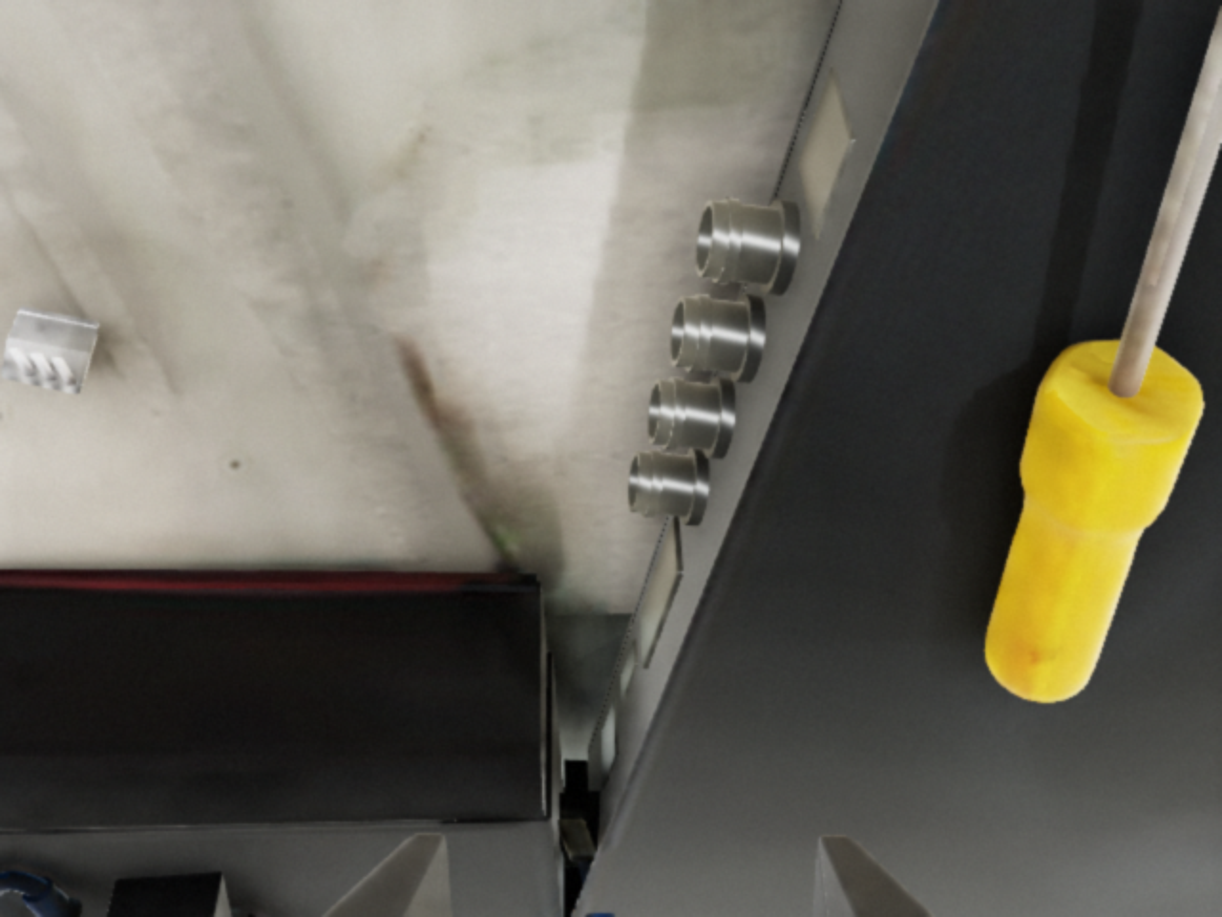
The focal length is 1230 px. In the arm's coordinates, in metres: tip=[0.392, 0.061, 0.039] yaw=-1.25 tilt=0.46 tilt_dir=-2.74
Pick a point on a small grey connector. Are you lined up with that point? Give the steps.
Small grey connector: at (35, 337)
Where the gripper would land: (608, 256)
Gap right in the picture ≈ -0.082 m
Gap up in the picture ≈ -0.006 m
Picture right, in the arm's axes = (cos(yaw), sin(yaw)) = (cos(-1.25), sin(-1.25)) = (0.315, -0.949)
Picture up, in the arm's axes = (-sin(yaw), cos(yaw)) = (0.949, 0.315)
Move = gap right × picture right + gap up × picture up = -0.082 × (0.315, -0.949) + (-0.006) × (0.949, 0.315) = (-0.032, 0.076) m
New position = tip + move = (0.392, 0.061) + (-0.032, 0.076) = (0.360, 0.137) m
Distance to move = √((-0.032)² + 0.076²) = 0.082 m
Lined up (within 0.02 m)? 0.082 ≥ 0.02, so no
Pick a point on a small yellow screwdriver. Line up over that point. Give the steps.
Small yellow screwdriver: at (1098, 474)
Where the gripper would land: (608, 256)
Gap right in the picture ≈ 0.047 m
Gap up in the picture ≈ 0.018 m, ignoring height (the point only appears below the landing spot because of the viewpoint)
Picture right, in the arm's axes = (cos(yaw), sin(yaw)) = (cos(-1.25), sin(-1.25)) = (0.315, -0.949)
Picture up, in the arm's axes = (-sin(yaw), cos(yaw)) = (0.949, 0.315)
Move = gap right × picture right + gap up × picture up = 0.047 × (0.315, -0.949) + 0.018 × (0.949, 0.315) = (0.032, -0.039) m
New position = tip + move = (0.392, 0.061) + (0.032, -0.039) = (0.424, 0.022) m
Distance to move = √(0.032² + (-0.039)²) = 0.050 m
Lined up before moving (within 0.02 m)? 0.050 ≥ 0.02, so no
